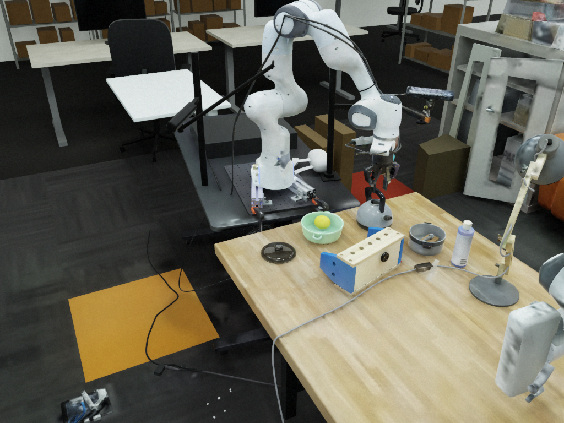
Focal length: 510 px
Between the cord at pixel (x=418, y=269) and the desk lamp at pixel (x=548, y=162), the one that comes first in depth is the desk lamp.
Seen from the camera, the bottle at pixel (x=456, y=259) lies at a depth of 1.68 meters.
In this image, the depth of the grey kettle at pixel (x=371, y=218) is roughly 1.86 meters.
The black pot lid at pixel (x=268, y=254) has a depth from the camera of 1.73 meters.
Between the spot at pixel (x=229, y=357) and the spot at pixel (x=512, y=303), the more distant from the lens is the spot at pixel (x=229, y=357).
